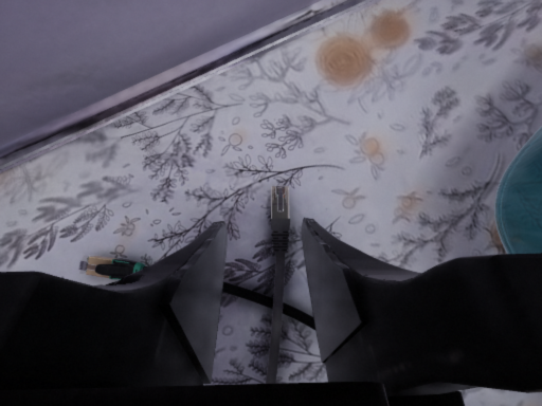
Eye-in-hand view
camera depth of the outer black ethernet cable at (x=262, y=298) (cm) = 17.5
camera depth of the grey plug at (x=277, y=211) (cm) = 17.8
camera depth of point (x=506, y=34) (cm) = 19.9
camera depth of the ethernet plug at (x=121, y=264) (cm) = 17.3
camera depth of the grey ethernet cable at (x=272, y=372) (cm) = 16.1
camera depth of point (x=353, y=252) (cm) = 9.1
